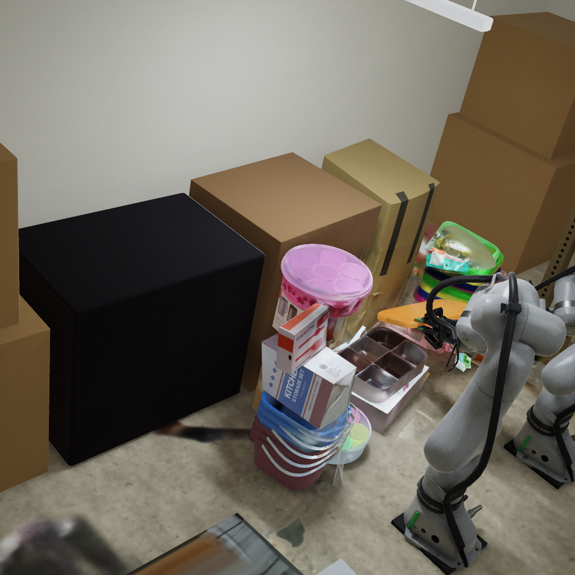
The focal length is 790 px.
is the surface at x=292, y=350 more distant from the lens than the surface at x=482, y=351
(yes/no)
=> no
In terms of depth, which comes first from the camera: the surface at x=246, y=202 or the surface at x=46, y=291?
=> surface at x=46, y=291
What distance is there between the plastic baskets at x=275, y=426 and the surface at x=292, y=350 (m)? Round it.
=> 0.3
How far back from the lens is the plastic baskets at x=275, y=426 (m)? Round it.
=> 2.1
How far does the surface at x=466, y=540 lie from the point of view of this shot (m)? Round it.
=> 2.1
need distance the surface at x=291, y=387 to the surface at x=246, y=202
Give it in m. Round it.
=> 0.6
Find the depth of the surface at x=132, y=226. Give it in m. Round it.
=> 2.2
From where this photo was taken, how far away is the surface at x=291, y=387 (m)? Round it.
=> 2.1
